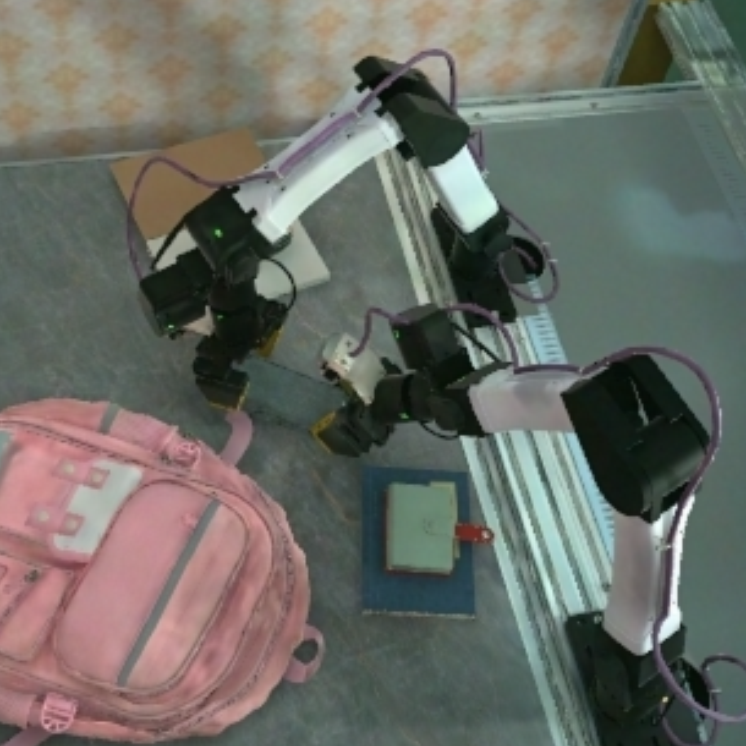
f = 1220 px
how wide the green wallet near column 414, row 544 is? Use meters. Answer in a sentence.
The span of the green wallet near column 414, row 544 from edge to edge is 0.08 m.
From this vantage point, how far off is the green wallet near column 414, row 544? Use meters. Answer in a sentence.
The distance between the lens and the green wallet near column 414, row 544 is 1.37 m.
